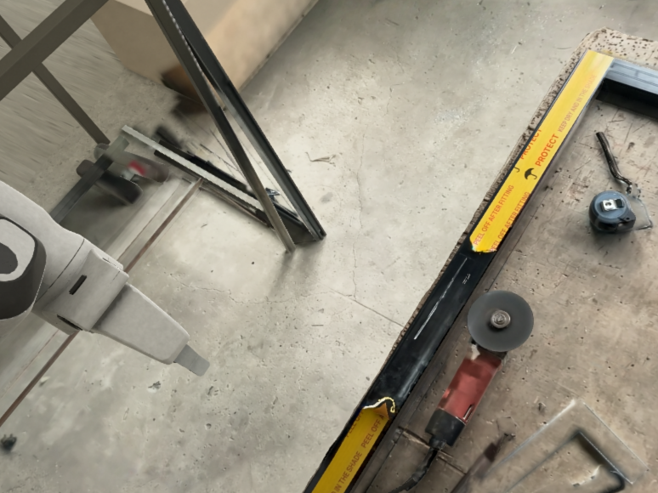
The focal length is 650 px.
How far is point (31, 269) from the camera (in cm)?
54.7
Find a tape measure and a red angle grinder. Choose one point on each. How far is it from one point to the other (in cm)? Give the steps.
Tape measure: pixel (612, 217), depth ≈ 108.6 cm
Red angle grinder: pixel (506, 320), depth ≈ 100.2 cm
Offset in the image plane ≈ 25.8 cm
Depth offset = 108.6 - 100.2 = 8.4 cm
Total distance = √(offset in the image plane² + depth offset²) = √(25.8² + 8.4²) = 27.1 cm
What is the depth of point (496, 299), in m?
1.021
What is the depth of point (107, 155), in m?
2.061
